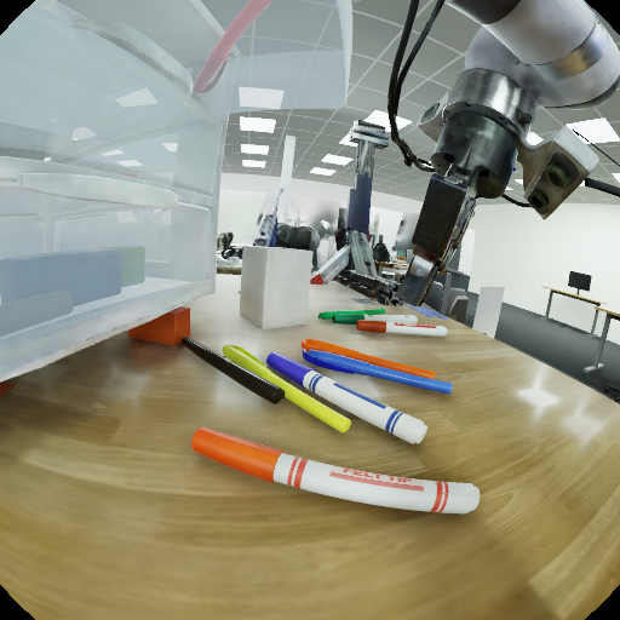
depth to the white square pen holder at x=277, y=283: 32.8 centimeters.
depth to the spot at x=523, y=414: 17.4 centimeters.
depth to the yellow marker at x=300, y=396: 17.9 centimeters.
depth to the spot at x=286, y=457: 11.5 centimeters.
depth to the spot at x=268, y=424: 16.0 centimeters.
